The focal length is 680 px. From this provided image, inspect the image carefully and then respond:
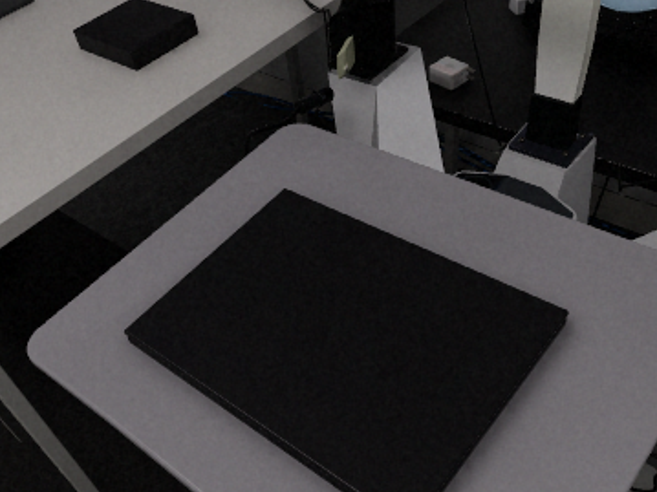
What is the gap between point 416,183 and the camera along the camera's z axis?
732mm

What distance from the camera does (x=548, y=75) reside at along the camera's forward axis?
0.790 m

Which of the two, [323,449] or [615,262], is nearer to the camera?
[323,449]

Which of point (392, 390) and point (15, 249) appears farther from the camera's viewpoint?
point (15, 249)

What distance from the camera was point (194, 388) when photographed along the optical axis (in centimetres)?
56.9

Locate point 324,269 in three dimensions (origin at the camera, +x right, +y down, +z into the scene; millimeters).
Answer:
(-4, 24, 623)

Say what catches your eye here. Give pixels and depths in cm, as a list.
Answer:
- black case [158,24]: 118.1 cm
- laptop computer [365,394]: 51.3 cm

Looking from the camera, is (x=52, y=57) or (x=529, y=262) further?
(x=52, y=57)

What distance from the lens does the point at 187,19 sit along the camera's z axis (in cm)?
118.8

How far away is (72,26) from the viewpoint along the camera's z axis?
4.289 ft

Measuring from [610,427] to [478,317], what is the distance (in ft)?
0.428

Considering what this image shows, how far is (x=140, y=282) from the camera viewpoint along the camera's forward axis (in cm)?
67.9

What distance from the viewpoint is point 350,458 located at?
47.3cm

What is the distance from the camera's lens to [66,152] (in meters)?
0.993

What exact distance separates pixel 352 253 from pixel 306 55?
1.763 m

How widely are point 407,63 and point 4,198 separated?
591mm

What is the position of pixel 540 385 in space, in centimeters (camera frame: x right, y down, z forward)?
(16.5, 10.9, 52.3)

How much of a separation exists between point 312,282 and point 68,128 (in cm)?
60.2
